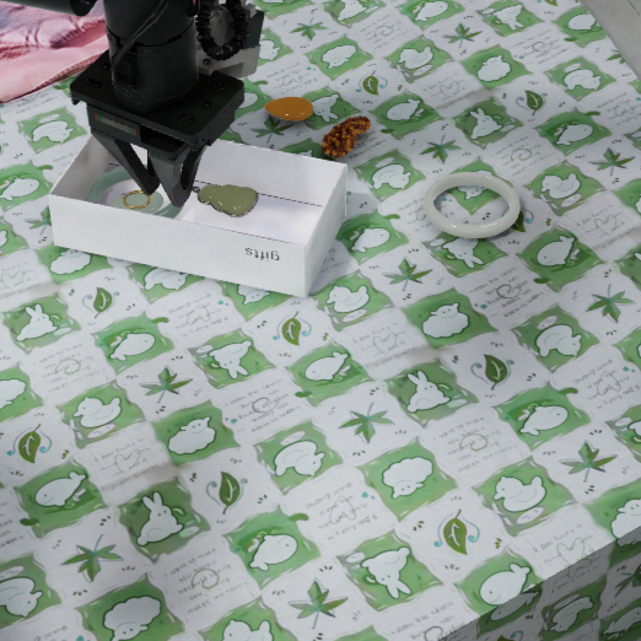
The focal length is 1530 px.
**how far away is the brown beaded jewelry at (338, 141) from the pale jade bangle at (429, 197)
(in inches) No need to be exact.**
4 inches

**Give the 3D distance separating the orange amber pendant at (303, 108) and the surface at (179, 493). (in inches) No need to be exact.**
15 inches

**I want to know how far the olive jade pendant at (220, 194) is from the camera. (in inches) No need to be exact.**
44 inches

